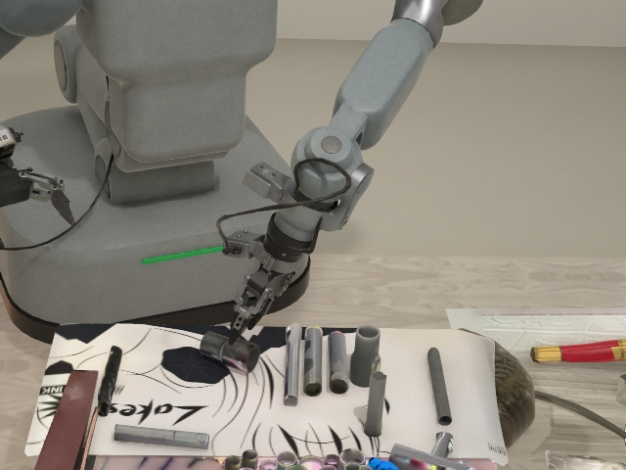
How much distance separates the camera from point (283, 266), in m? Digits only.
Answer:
1.71
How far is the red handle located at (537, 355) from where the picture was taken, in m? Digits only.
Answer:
2.38
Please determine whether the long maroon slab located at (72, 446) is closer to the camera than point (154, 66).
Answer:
Yes.
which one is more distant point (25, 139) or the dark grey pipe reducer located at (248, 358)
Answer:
point (25, 139)
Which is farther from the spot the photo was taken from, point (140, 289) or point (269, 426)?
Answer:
point (140, 289)
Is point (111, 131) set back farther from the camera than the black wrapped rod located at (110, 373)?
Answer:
Yes.
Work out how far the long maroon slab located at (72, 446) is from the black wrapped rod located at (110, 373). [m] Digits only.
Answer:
0.16
